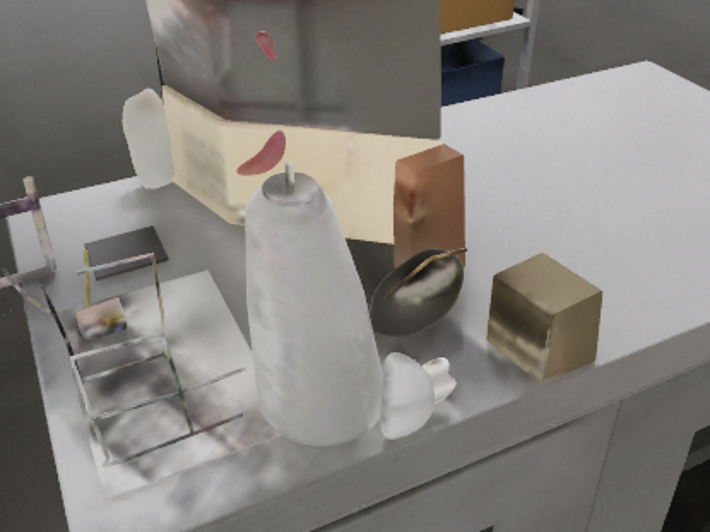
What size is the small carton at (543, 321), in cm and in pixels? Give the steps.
True size ≈ 9.9 cm
Endpoints: (537, 381), (550, 257)
Size in the image = √((550 − 537)² + (381 − 257)²) = 125 px
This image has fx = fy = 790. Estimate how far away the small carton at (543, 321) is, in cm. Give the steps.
Depth = focal length × true size / size in the image = 790 × 9.9 / 125 = 62.6 cm
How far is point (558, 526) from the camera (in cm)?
75.1
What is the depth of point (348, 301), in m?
0.535
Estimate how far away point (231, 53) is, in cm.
71.6
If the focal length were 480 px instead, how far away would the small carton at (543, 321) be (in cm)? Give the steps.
Depth = focal length × true size / size in the image = 480 × 9.9 / 125 = 38.0 cm
